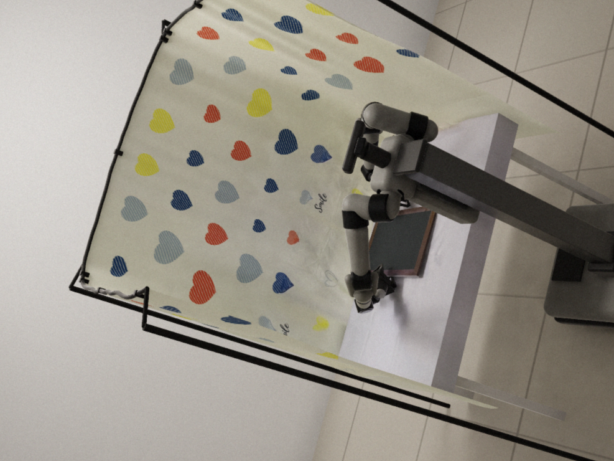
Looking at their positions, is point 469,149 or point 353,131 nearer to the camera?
point 353,131

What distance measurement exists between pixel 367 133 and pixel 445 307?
69.9cm

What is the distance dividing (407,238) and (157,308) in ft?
3.690

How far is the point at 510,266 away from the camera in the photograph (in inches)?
153.38

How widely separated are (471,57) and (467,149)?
5.557ft

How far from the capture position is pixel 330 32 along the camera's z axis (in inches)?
114.18

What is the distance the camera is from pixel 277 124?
3.445 metres

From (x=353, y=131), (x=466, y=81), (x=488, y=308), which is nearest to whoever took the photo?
(x=353, y=131)

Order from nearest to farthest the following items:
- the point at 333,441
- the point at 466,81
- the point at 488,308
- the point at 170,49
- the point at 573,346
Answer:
the point at 466,81, the point at 170,49, the point at 573,346, the point at 488,308, the point at 333,441

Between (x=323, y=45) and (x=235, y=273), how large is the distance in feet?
3.181

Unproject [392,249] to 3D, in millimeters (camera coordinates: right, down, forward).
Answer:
(349, 78, 3396)

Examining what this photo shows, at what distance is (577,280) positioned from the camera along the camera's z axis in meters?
3.253

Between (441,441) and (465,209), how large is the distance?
1482 mm

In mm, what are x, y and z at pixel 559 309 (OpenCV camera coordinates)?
(1003, 315, 3295)

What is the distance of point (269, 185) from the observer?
3.465m

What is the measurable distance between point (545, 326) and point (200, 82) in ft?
5.873

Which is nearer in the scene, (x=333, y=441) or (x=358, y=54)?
(x=358, y=54)

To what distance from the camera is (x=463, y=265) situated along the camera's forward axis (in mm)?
3039

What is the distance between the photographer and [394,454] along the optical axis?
13.593ft

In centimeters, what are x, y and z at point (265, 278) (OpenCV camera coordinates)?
(-17.1, 19.5, 339.7)

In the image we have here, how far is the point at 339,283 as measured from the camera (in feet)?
11.798

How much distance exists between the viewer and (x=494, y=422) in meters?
3.651

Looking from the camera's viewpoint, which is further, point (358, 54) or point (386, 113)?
point (358, 54)
